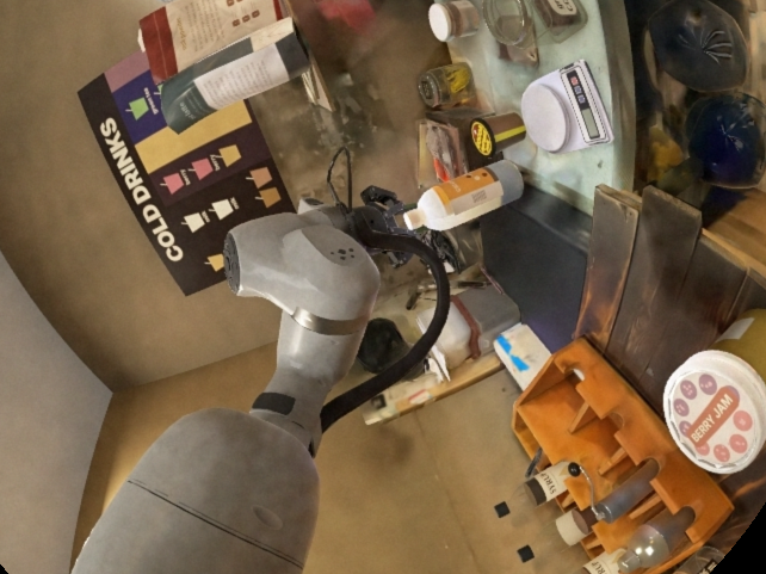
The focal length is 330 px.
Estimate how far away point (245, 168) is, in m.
0.889
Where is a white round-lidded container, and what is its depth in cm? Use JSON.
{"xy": [717, 345], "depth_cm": 16.8}
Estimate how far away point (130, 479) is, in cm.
10.8
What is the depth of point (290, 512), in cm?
12.0
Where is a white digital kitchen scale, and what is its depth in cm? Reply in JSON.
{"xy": [561, 109], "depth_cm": 49.1}
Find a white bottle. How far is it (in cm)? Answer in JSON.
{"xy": [476, 190], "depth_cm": 54.9}
